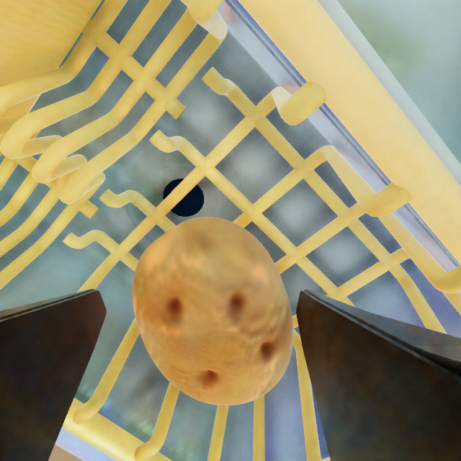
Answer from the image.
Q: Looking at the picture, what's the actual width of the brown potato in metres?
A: 0.051 m
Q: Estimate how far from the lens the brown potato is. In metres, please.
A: 0.104 m
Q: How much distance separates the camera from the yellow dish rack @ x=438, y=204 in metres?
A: 0.059 m
